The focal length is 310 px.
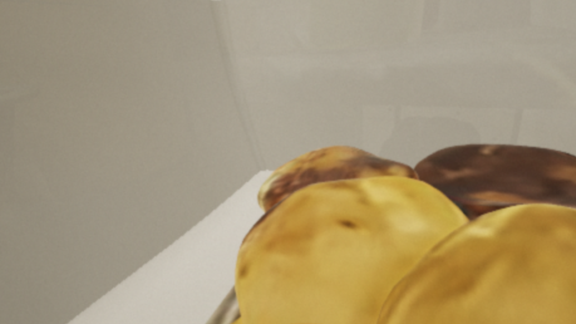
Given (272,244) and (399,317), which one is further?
(272,244)

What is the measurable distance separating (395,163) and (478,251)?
64 mm

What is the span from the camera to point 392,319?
0.217 feet

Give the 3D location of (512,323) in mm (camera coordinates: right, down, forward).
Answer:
(45, 33, 59)

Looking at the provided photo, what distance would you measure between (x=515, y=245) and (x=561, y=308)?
0.016 metres

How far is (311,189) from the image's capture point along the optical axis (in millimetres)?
111

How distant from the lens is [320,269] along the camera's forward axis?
0.268 feet

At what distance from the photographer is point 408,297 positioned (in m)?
0.070

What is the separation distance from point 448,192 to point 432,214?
0.075 ft

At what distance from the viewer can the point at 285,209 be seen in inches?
4.12

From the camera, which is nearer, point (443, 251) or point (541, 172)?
point (443, 251)

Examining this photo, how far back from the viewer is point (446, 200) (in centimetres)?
9.8

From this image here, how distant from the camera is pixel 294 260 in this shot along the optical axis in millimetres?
85

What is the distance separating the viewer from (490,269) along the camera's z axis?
0.230 ft

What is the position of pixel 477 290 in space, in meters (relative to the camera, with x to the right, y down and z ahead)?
(0.043, 0.029, 0.066)

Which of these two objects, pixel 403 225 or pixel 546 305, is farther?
pixel 403 225

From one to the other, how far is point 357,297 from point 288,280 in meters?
0.018
